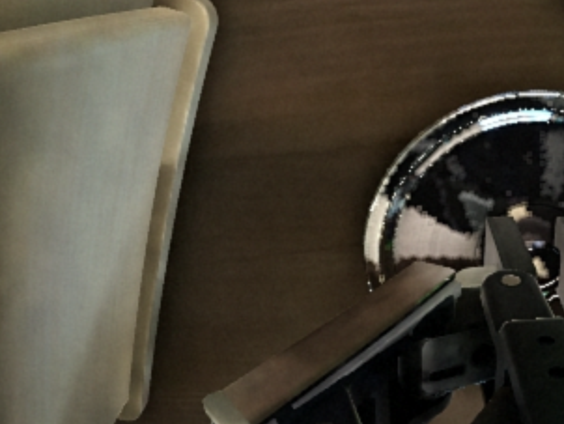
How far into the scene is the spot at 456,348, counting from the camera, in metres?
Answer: 0.114
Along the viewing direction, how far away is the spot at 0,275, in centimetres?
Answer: 9.5
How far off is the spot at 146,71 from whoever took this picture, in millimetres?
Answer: 134
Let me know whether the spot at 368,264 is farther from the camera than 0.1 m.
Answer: yes
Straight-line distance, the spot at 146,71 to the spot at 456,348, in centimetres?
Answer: 9.1
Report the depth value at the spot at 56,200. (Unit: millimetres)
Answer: 110
